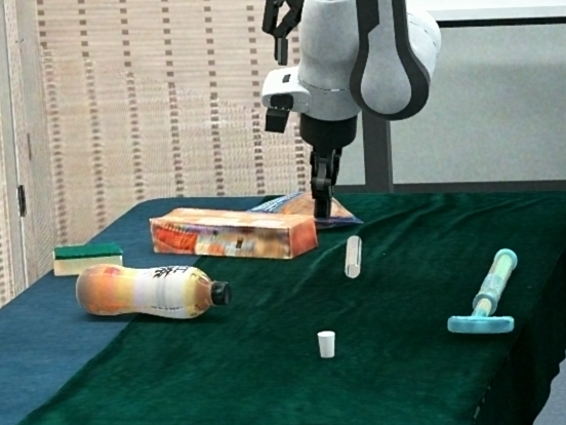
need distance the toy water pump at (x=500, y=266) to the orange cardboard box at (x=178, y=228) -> approximately 0.55 m
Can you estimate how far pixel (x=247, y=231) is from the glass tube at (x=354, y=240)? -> approximately 0.15 m
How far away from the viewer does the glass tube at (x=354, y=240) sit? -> approximately 3.90 m
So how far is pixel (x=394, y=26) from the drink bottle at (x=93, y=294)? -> approximately 0.52 m
